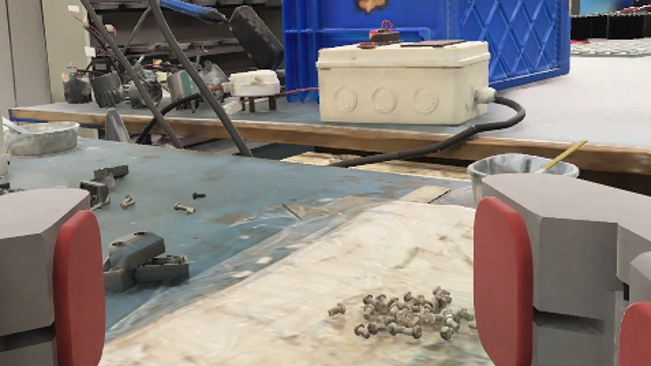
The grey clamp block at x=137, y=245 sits 32.6 centimetres from the camera.
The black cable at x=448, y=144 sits 70.9 centimetres from the camera.
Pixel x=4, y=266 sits 11.7 centimetres from the camera.
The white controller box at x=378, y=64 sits 78.1 centimetres from the camera.
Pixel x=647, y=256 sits 9.6 centimetres from the camera.
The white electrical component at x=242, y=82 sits 90.9 centimetres from the camera.
